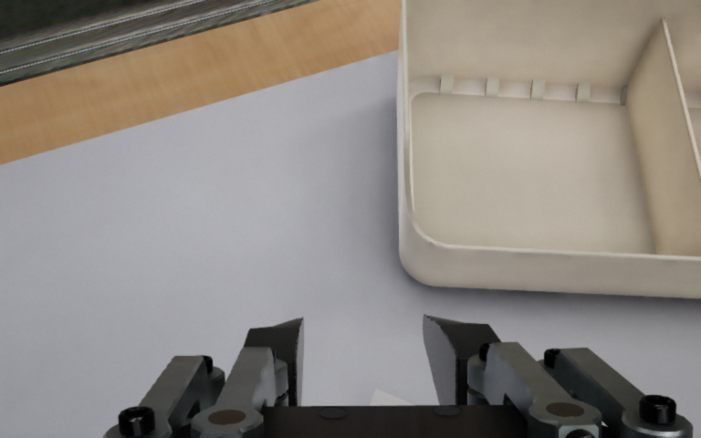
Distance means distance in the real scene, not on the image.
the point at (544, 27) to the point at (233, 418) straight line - 348 mm
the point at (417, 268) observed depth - 377 mm
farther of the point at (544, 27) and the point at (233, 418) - The point at (544, 27)
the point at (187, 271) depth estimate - 386 mm
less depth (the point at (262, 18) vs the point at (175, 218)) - The point at (175, 218)
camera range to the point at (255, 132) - 433 mm
